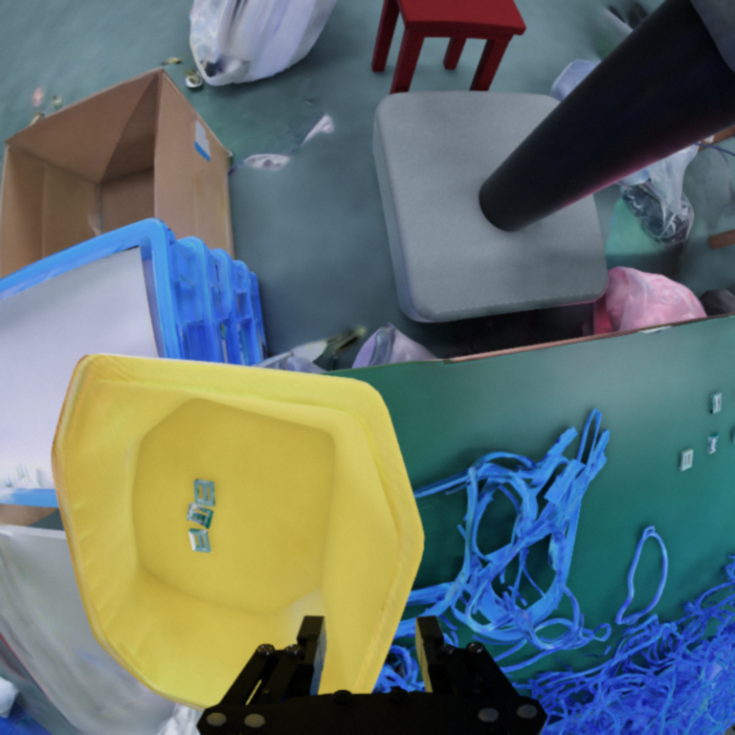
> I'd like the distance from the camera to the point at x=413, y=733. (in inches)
Roughly 2.4in.
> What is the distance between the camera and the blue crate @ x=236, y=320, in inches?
Roughly 28.6in.
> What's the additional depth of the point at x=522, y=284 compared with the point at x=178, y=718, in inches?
Roughly 17.4in.
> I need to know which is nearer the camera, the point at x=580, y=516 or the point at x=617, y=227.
The point at x=580, y=516.
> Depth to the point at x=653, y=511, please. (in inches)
Roughly 11.5in.
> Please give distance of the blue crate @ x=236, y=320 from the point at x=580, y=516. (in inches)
Roughly 26.5in.
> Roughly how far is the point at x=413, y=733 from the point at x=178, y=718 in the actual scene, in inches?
Roughly 18.4in.
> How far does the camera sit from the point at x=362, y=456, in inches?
Roughly 6.7in.
